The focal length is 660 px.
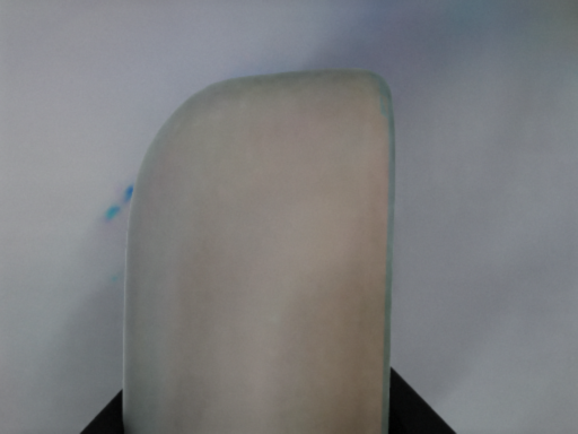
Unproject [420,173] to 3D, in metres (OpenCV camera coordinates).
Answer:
(0.033, -0.011, 0.164)

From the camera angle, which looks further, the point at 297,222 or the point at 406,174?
the point at 406,174

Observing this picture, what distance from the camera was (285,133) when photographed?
8.2 cm

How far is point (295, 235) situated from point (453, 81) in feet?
0.32

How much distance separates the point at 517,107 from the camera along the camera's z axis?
163mm

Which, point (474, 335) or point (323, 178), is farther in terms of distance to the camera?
point (474, 335)

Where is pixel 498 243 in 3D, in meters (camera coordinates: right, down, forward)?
(0.053, 0.007, 0.166)

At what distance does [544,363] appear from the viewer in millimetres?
170

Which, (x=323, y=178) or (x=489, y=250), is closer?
(x=323, y=178)

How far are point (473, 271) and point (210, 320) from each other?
0.330ft

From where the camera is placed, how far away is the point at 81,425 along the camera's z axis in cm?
16.9

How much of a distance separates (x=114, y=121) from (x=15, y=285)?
48mm

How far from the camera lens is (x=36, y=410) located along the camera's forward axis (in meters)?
0.17

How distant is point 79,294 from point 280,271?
0.10 metres

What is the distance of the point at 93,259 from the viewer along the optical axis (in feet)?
0.54

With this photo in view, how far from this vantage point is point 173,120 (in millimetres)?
89

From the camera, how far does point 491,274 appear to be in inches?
6.58
